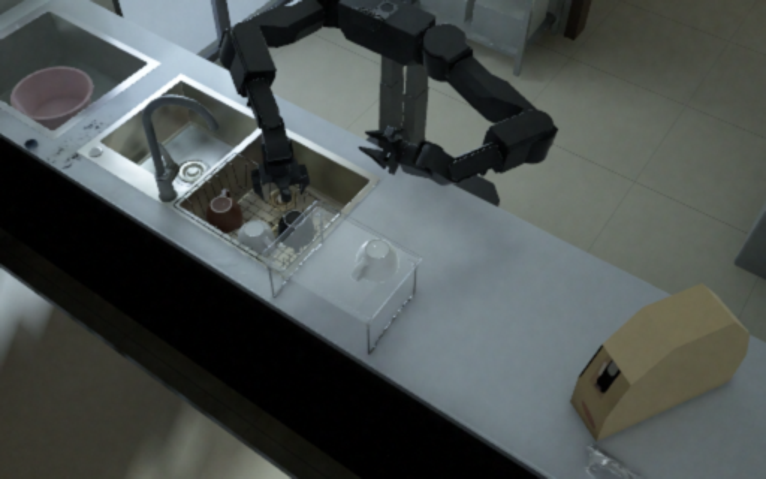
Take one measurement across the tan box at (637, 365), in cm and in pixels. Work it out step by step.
True size ≈ 38.5 cm
Edge pixels: (571, 396), (738, 320)
Size in the image = √((738 − 571)² + (396 − 320)²) = 183 px
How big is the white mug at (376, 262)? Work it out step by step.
True size ≈ 9.9 cm
Edge pixels: (372, 281), (383, 239)
Size in the image = √((383 − 372)² + (281 − 239)²) = 43 px
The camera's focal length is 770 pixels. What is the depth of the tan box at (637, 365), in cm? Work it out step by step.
Depth = focal length × true size ÷ size in the image = 770 × 38.5 ÷ 183 = 162.0 cm
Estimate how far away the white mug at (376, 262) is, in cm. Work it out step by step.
Depth = focal length × true size ÷ size in the image = 770 × 9.9 ÷ 43 = 177.3 cm
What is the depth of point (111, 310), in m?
2.873
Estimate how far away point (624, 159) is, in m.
3.406
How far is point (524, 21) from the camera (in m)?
3.508
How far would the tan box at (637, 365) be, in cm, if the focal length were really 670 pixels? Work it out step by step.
Depth = focal length × true size ÷ size in the image = 670 × 38.5 ÷ 183 = 141.0 cm
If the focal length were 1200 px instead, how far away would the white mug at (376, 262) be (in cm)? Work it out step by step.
Depth = focal length × true size ÷ size in the image = 1200 × 9.9 ÷ 43 = 276.3 cm
